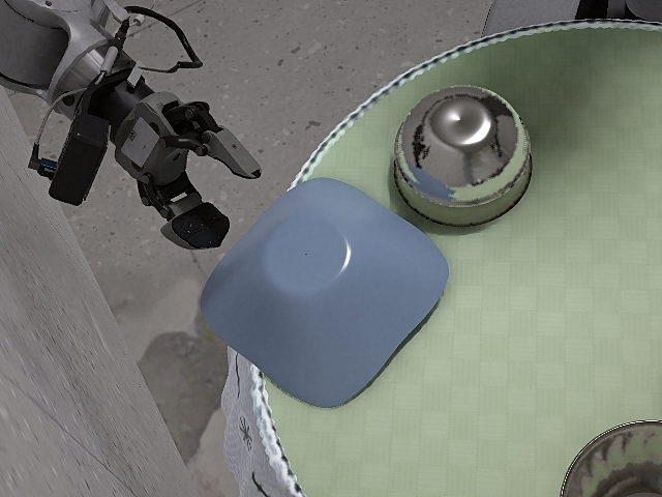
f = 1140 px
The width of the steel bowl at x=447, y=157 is 11 centimeters.
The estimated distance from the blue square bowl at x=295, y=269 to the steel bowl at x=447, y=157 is 16 centimeters.
